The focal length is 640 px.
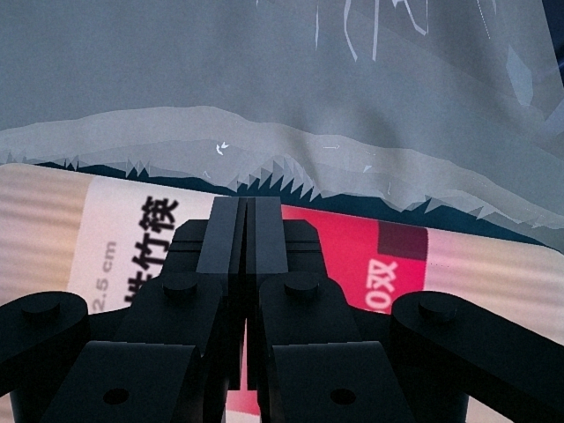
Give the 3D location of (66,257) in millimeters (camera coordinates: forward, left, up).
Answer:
(228, 77, -17)

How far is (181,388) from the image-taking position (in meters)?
0.064

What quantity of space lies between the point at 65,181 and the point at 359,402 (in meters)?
0.194

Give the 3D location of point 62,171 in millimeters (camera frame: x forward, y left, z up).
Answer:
(238, 82, 15)

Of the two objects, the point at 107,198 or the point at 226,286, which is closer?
the point at 226,286

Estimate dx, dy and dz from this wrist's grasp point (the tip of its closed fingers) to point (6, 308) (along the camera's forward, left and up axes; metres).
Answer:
(-0.044, 0.030, -0.005)

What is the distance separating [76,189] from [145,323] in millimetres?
161

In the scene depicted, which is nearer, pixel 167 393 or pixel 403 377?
pixel 167 393

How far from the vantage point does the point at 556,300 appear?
231mm

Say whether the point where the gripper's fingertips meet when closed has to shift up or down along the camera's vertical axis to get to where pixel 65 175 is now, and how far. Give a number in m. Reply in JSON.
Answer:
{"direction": "up", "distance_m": 0.022}

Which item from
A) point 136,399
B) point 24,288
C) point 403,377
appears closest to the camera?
point 136,399

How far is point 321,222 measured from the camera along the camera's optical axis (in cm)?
23.4

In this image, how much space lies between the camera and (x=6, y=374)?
76 millimetres

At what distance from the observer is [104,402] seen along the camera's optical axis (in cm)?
6.1

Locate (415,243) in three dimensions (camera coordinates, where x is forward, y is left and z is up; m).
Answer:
(0.233, -0.048, -0.012)

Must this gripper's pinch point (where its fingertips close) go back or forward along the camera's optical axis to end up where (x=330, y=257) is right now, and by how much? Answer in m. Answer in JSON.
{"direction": "forward", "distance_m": 0.100}

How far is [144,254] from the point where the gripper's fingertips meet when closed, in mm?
107

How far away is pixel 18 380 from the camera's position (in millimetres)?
78

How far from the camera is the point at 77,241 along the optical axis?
22.9cm

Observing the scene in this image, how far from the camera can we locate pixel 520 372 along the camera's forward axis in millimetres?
75

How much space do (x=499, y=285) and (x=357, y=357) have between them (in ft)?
0.580

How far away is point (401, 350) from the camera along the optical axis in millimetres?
85

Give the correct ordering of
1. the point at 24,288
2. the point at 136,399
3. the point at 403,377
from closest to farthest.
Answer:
the point at 136,399 < the point at 403,377 < the point at 24,288

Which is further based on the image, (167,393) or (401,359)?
(401,359)

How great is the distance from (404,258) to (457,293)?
0.073 ft

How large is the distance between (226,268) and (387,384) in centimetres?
4.2
